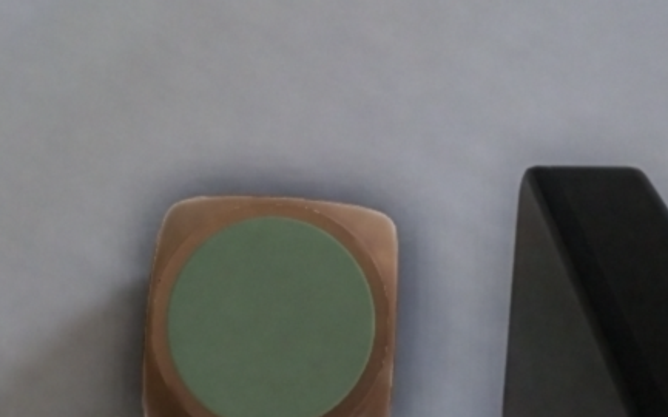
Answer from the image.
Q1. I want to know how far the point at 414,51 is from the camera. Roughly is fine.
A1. 11 cm

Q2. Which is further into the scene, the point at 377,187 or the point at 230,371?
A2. The point at 377,187

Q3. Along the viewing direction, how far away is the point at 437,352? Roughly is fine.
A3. 11 cm

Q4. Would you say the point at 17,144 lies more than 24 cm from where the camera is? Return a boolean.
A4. False

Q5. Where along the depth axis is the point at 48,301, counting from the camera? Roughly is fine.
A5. 11 cm

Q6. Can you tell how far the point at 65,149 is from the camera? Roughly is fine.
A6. 11 cm

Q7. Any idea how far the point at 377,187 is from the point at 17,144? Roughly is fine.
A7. 4 cm

